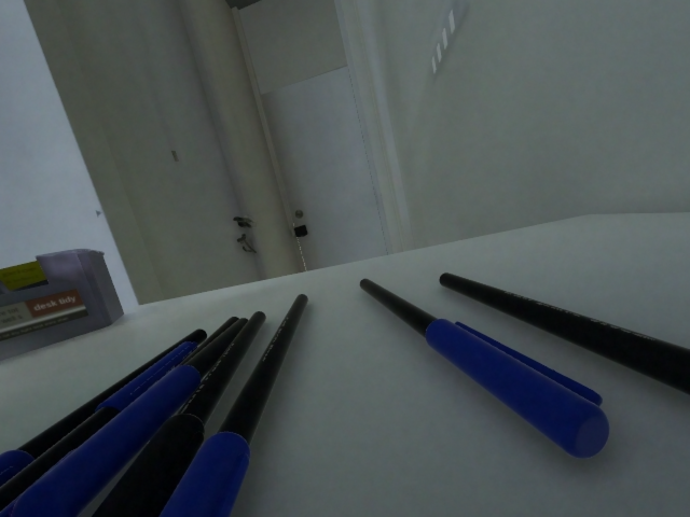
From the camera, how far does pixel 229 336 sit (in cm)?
12.1

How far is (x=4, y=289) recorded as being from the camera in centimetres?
27.1

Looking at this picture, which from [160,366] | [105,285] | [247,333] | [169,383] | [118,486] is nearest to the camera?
[118,486]

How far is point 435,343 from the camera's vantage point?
0.08 m

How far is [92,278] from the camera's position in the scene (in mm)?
274

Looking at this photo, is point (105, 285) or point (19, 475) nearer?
point (19, 475)

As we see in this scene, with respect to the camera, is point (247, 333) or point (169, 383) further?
point (247, 333)

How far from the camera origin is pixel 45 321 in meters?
0.25

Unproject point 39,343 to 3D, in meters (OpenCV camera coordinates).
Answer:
(-0.337, 0.093, 0.250)

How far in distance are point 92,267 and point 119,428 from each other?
0.34 metres

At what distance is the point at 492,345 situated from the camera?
0.07 metres

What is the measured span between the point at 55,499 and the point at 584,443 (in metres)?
0.10

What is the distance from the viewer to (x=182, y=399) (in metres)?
0.07

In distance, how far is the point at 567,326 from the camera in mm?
69

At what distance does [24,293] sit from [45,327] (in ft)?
0.14

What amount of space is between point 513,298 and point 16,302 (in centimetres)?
43.9

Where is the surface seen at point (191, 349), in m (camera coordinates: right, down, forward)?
(-0.080, 0.047, 0.118)
